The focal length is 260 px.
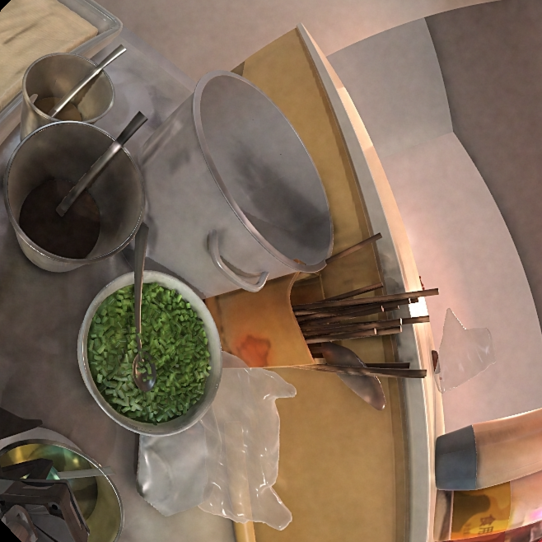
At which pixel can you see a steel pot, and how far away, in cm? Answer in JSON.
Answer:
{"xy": [233, 190], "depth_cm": 50.7}

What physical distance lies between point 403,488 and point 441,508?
0.363 feet

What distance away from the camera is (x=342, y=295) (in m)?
0.322

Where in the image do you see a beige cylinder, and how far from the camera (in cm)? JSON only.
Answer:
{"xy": [463, 456], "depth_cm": 22.7}

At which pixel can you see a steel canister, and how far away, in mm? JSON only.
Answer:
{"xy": [55, 86], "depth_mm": 202}

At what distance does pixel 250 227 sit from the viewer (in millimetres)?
220

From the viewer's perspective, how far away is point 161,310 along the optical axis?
0.270 meters

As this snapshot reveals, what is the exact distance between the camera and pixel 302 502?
285 millimetres

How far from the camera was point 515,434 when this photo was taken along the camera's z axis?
199mm

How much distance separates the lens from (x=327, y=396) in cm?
32.8

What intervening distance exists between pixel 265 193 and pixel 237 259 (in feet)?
0.849

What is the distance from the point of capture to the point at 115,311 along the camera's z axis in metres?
0.225

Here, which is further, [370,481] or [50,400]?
[370,481]

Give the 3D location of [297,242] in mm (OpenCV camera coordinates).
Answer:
(43, -46, 424)

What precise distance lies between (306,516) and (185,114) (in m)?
0.535

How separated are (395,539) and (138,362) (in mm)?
391

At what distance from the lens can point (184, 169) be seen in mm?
217

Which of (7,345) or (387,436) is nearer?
(7,345)

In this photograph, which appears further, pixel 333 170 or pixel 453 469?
pixel 333 170

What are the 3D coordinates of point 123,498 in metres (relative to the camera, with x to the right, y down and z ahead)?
(-0.181, 0.269, 0.197)

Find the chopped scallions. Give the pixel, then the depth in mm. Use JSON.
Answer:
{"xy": [114, 352], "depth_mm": 212}
